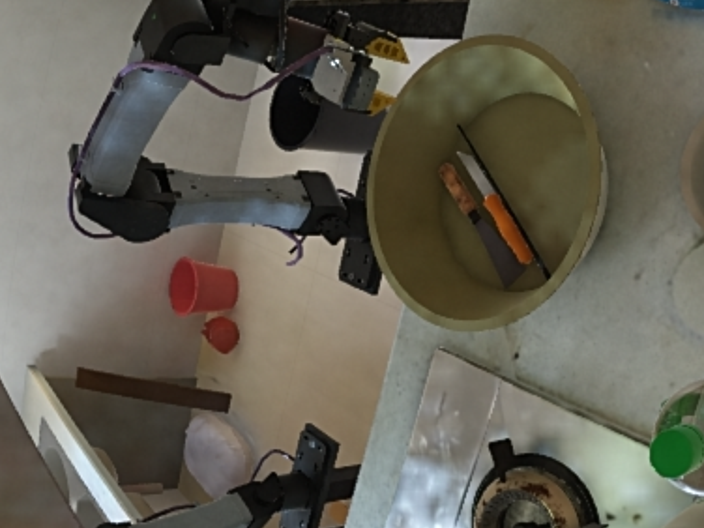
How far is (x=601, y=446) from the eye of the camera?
29.79 inches

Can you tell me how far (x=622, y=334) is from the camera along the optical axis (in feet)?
2.489

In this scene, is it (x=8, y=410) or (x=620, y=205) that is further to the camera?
(x=620, y=205)

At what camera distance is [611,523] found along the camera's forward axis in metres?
0.736

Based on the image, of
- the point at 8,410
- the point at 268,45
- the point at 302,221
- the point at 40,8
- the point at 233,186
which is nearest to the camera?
the point at 8,410

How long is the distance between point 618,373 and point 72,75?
2.122 m

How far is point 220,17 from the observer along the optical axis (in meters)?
0.657

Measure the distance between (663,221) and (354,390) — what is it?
1556mm

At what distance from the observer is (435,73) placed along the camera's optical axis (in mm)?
876

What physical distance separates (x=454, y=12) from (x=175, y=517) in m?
1.580

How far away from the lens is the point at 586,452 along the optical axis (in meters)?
0.771

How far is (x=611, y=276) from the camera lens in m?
0.775

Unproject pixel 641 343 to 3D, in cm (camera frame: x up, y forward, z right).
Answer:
(-9.1, 74.0, 31.9)

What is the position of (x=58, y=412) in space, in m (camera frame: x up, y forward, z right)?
(-0.497, 2.146, -0.942)

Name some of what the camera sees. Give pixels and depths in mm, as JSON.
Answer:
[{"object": "olive basin", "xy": [549, 160], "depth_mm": 841}, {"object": "pan support", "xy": [502, 450], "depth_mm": 815}]

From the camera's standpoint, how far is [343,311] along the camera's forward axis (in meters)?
2.250

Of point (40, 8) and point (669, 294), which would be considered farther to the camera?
point (40, 8)

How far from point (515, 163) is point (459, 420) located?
13.43 inches
